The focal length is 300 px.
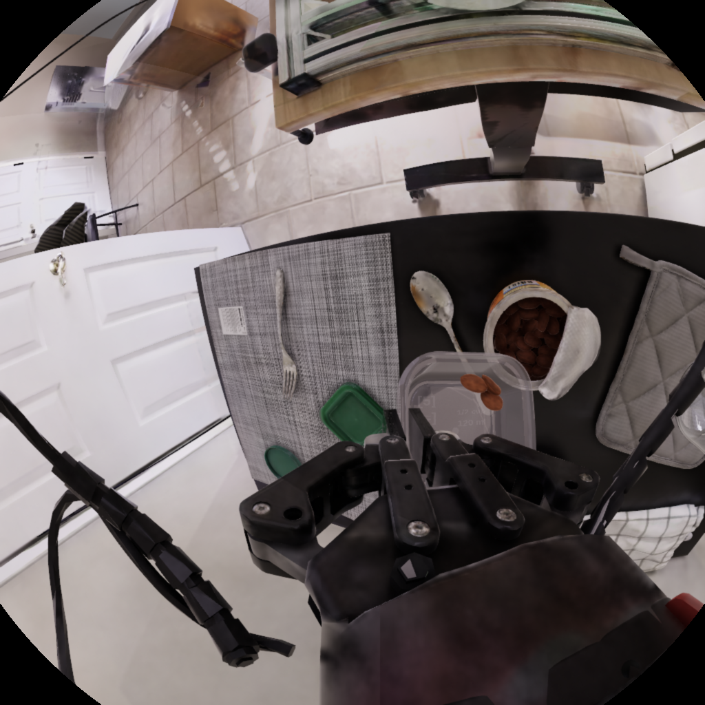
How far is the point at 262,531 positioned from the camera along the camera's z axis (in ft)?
0.238

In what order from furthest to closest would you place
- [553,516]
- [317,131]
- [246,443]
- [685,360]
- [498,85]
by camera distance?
[246,443], [317,131], [498,85], [685,360], [553,516]

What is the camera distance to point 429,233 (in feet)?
0.890

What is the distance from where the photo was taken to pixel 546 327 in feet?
0.704

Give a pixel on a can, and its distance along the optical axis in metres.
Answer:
[580,330], 0.178 metres

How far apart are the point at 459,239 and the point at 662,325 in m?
0.228

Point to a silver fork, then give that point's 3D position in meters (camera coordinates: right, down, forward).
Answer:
(288, 366), at (-0.089, 0.020, 0.411)

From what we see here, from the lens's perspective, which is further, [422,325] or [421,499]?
[422,325]

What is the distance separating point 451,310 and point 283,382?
9.97 inches

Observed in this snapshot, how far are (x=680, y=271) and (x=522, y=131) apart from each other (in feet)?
1.187

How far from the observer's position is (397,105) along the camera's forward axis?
291 mm

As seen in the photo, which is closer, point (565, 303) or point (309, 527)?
point (309, 527)

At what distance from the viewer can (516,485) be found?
102mm

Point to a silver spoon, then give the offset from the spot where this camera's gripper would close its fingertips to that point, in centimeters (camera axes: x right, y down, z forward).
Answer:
(437,297), offset (5.8, -9.7, 12.0)

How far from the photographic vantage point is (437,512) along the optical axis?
79 millimetres

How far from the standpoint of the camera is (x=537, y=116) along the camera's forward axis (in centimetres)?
28.4

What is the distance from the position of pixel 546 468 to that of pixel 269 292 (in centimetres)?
37.0

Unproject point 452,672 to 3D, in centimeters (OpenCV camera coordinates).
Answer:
(1.2, 3.9, 1.9)

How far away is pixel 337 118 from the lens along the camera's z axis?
32.1 centimetres

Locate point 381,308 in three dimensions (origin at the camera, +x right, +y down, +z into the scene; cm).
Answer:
(3.1, -4.7, 32.0)
